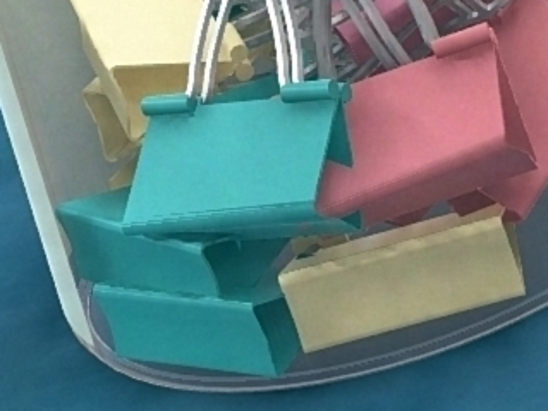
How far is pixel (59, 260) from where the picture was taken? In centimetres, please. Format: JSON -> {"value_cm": 45.3}
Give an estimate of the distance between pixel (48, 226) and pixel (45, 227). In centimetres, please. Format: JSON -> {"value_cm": 0.3}
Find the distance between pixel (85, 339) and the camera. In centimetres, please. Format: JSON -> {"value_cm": 45.7}
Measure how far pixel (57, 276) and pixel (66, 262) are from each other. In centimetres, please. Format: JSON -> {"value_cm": 0.9}
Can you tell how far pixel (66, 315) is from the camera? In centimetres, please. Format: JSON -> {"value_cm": 46.5}
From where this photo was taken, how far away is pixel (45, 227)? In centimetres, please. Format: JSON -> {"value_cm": 45.3}
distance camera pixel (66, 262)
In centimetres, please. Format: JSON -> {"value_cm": 45.0}
